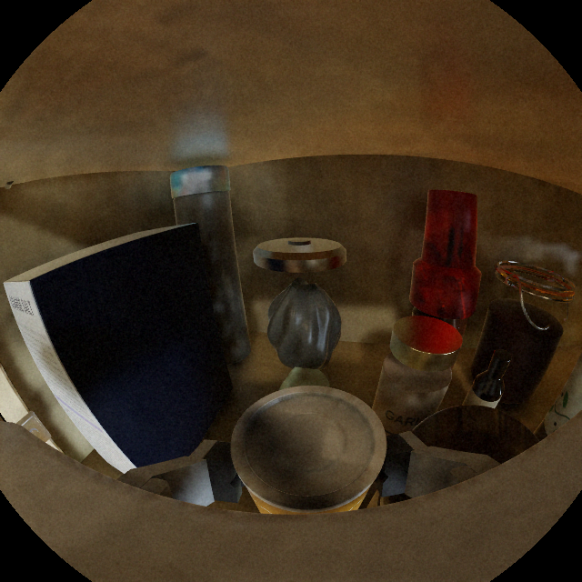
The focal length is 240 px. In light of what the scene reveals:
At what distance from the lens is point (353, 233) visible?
0.25 m

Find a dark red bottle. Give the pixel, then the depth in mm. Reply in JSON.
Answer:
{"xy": [454, 225], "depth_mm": 149}

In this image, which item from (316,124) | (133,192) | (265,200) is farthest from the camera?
(265,200)

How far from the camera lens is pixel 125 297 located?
0.355ft

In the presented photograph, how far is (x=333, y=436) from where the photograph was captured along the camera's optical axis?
6.6 centimetres

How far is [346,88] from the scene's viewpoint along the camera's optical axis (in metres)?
0.07

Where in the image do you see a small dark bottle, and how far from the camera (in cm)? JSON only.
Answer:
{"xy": [490, 386], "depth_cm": 12.4}

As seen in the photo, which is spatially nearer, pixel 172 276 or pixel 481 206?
pixel 172 276

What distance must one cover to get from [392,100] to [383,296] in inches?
8.64

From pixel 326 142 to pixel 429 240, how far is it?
0.12 m

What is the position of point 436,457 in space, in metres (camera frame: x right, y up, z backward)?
(0.041, -0.047, -0.048)

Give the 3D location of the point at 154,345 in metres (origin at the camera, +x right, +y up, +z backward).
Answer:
(-0.083, -0.033, -0.129)

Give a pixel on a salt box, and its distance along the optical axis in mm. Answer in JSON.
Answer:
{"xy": [130, 349], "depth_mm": 110}

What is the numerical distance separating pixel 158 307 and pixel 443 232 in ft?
0.68

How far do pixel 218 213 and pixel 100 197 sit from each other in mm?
114

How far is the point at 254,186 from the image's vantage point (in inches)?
10.50

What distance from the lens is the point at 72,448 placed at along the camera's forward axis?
0.12m

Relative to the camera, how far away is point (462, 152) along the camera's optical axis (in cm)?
14.9

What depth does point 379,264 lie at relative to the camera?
258 millimetres

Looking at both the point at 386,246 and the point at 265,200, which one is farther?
the point at 265,200
